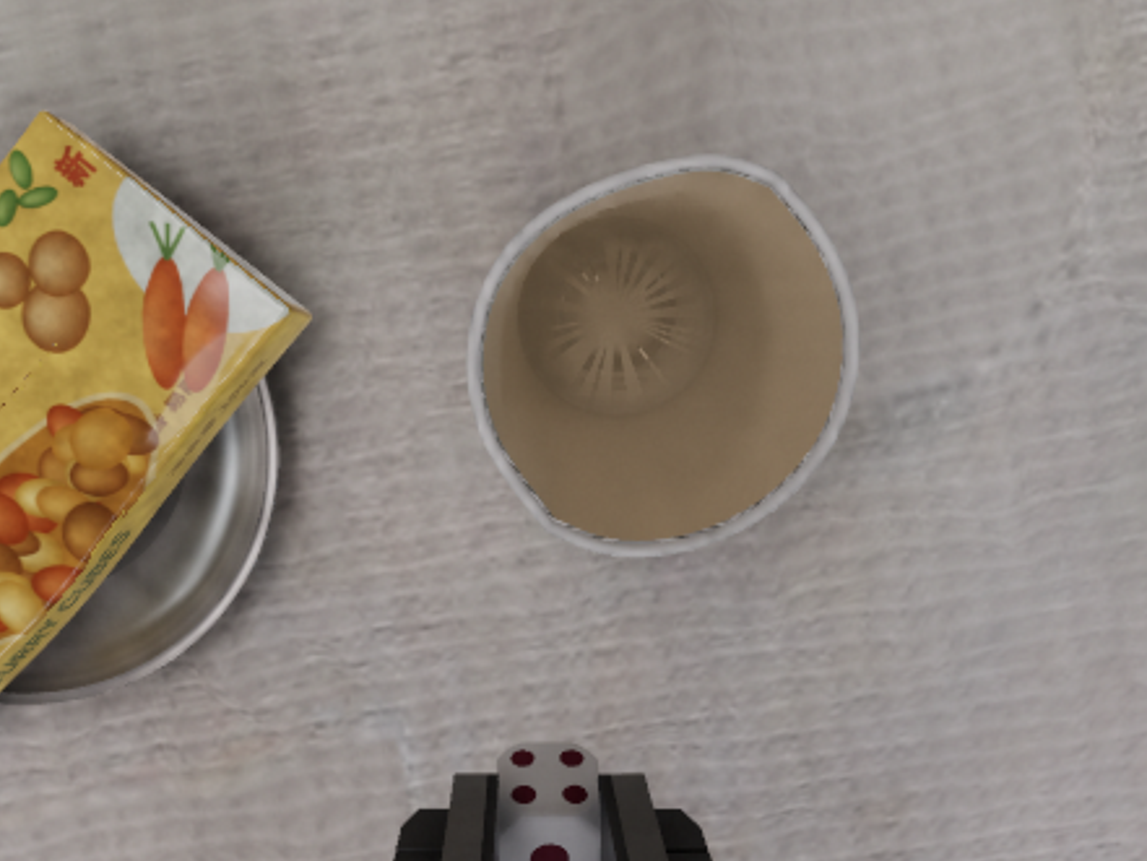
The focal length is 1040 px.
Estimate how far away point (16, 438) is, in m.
0.25
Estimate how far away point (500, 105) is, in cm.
27.3
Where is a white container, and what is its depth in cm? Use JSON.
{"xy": [667, 435], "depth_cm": 25.3}
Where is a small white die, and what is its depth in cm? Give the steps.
Position in the image: (552, 828)
Endpoints: (499, 821), (600, 819)
Span in pixels = sqrt((600 - 499)**2 + (821 - 819)**2) = 101 px
Physical span ~ 1.5 cm
Depth = focal length * physical span / span in pixels = 1040 * 1.5 / 101 = 15.4 cm
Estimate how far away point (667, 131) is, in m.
0.27
